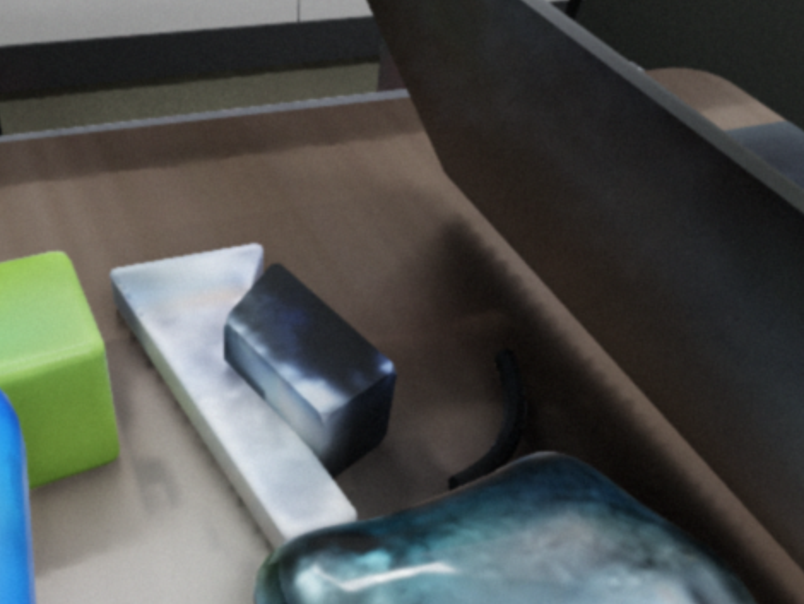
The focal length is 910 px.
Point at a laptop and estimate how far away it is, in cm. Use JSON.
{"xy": [763, 320], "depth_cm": 18.3}
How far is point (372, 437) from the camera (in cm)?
30.0
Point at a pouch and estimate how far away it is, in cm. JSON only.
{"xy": [548, 591], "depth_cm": 22.0}
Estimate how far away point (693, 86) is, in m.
0.556
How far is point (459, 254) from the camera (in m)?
0.397
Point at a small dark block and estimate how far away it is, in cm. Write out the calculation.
Pixel: (272, 355)
Edge pixels: (192, 422), (346, 321)
Span in the image = √((346 − 192)² + (422 − 321)²) = 184 px
True span ≈ 6.0 cm
Depth = focal length × true span ÷ span in the image = 910 × 6.0 ÷ 184 = 29.7 cm
